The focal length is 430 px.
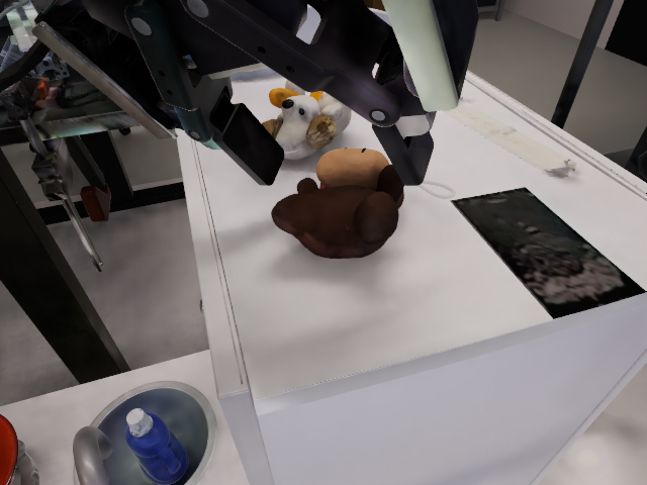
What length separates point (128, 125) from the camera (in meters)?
0.502

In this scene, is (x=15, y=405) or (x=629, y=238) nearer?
(x=629, y=238)

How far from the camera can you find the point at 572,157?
0.275 m

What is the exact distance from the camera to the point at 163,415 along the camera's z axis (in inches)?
22.96

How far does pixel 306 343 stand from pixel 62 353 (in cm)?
80.9

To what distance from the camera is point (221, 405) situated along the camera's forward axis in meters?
0.156

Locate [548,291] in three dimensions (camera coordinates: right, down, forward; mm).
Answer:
(100, 22, 191)

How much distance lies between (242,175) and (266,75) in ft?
0.533

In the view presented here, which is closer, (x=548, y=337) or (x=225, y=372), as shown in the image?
(x=225, y=372)

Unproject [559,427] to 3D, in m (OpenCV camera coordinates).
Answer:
(0.176, 0.138, 0.319)

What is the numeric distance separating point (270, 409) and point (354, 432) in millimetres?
69

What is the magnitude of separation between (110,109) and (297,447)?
44.8 centimetres

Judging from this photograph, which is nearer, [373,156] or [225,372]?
[225,372]

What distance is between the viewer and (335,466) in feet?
0.760

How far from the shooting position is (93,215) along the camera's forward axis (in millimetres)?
608

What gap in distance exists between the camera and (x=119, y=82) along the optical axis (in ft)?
0.547

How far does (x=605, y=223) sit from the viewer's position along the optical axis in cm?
22.6
